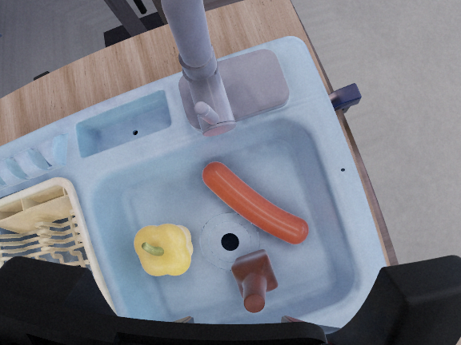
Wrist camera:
### What left/right and up/down correction puts the grey toy faucet knob dead ahead of the jaws?
9 millimetres to the left, then 77 millimetres up

### Do you know how far the fingertips are from the yellow dish rack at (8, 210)?
289 millimetres

### Quick sanity check: is the yellow bell pepper closer than 240 millimetres to the end effector tips? Reply YES or NO.
YES

### How far is the red orange toy sausage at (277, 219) from the end of the gripper fingers?
140 millimetres

### Can you tell me how I should move the hand, sideways, vertically and forward or back, to get to the spot at (228, 96)?
5 millimetres to the left, then 92 millimetres up, then 146 millimetres forward

### Please say if the grey toy faucet spout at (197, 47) is on the left or right of the tool.
Left

